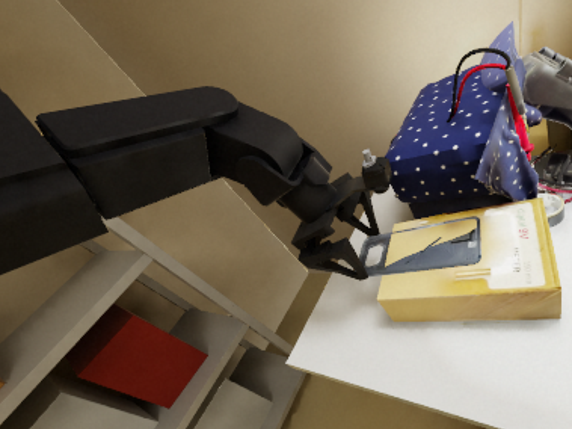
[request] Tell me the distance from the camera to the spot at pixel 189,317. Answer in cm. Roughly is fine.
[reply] In camera coordinates, the spot at pixel 189,317 has a depth of 124 cm.
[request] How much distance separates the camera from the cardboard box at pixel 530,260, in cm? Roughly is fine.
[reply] In camera coordinates, the cardboard box at pixel 530,260 has a depth of 24 cm.
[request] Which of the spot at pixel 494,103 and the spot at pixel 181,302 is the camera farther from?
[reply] Of the spot at pixel 494,103 and the spot at pixel 181,302, the more remote from the camera is the spot at pixel 181,302.
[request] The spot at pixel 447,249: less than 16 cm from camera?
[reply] no
